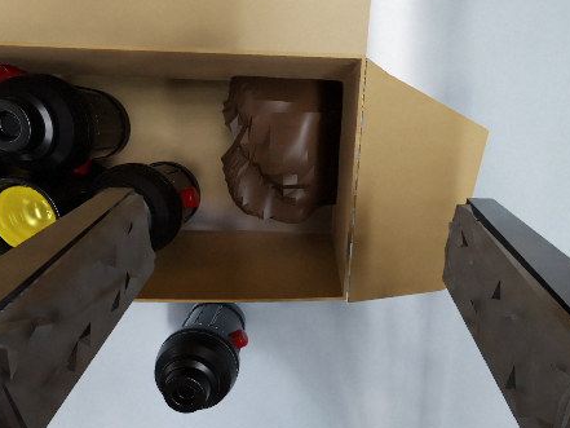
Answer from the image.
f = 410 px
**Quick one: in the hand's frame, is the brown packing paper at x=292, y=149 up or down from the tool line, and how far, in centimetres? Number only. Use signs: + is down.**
1.3

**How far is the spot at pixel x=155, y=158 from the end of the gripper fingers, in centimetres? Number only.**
16.5

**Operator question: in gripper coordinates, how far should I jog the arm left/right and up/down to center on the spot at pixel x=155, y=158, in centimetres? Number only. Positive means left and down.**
[8.0, 2.6]

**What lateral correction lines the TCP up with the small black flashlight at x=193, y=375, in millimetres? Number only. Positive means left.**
47

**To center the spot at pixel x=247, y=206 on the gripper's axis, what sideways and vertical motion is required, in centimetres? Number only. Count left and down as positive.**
[2.8, 4.0]

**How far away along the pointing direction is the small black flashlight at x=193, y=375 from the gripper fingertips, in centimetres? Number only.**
6.4

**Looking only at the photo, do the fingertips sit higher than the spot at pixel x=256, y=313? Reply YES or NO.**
YES

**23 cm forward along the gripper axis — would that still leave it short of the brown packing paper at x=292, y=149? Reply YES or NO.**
NO

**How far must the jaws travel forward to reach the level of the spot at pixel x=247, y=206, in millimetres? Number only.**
114

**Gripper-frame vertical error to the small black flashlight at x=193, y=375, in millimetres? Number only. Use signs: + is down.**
99

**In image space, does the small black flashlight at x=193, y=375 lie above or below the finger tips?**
below

